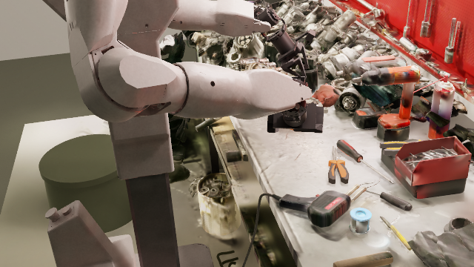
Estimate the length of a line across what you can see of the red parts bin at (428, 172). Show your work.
Actual size ≈ 18.4 cm
Edges: (394, 166), (471, 155)
Apparent size = √((471 − 394)² + (166 − 155)²) = 78 px
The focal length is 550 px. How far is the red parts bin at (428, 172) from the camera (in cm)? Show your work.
Depth = focal length × actual size / apparent size = 550 × 18.4 / 78 = 129.7 cm
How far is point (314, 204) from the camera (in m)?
1.324
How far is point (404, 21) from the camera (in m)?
2.061
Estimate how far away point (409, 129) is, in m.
1.628
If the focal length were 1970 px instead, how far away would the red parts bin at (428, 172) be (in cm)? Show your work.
Depth = focal length × actual size / apparent size = 1970 × 18.4 / 78 = 464.7 cm
